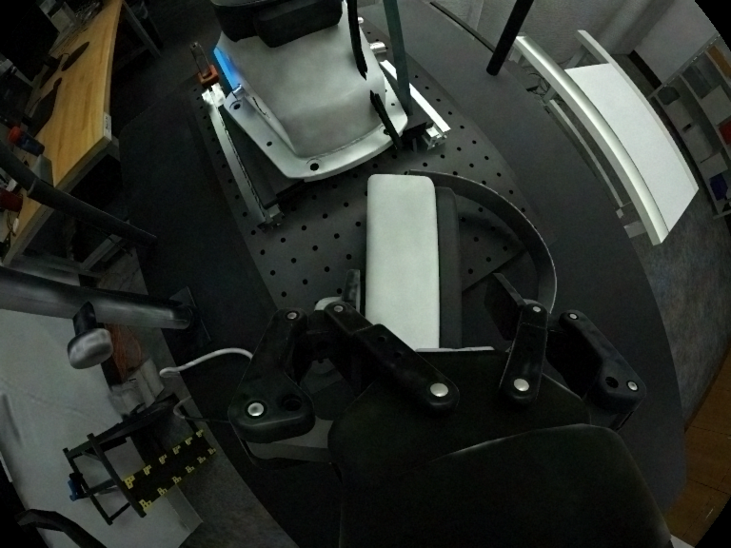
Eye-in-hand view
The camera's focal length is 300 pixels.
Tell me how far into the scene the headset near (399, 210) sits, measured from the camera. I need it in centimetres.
22.3 centimetres.
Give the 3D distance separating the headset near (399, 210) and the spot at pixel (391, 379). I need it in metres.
0.163 metres.
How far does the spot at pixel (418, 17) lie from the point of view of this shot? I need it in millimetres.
381 millimetres.
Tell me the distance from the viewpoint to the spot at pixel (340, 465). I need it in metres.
0.063 metres.
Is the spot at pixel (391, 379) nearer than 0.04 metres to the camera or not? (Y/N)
N.
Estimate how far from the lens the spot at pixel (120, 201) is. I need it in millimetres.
1054 millimetres.
